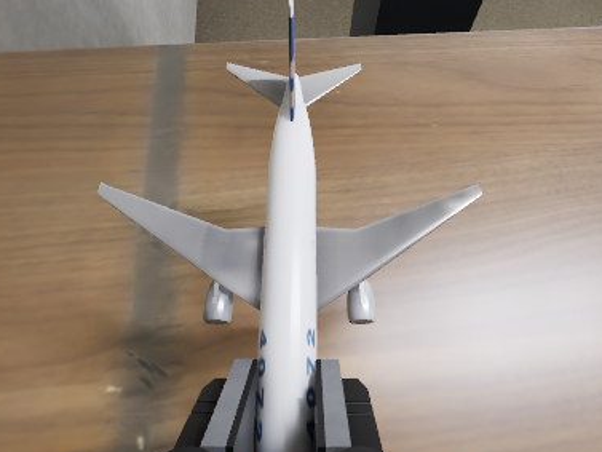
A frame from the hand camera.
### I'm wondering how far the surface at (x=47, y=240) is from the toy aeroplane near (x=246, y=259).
about 14.3 cm

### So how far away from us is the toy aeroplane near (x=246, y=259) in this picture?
about 13.6 cm

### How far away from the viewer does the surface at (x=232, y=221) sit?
about 22.8 cm

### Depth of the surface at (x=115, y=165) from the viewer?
about 24.2 cm

